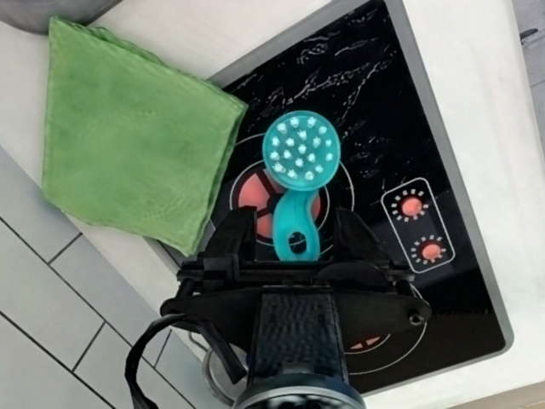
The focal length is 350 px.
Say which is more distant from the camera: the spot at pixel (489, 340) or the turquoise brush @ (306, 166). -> spot at pixel (489, 340)
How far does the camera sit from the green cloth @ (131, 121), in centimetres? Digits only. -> 18.9
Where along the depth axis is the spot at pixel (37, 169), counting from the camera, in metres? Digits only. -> 0.219
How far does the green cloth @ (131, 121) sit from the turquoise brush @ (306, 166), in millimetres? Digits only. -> 96
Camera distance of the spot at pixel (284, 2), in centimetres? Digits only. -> 16.9
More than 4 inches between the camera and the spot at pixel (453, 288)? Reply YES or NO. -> YES
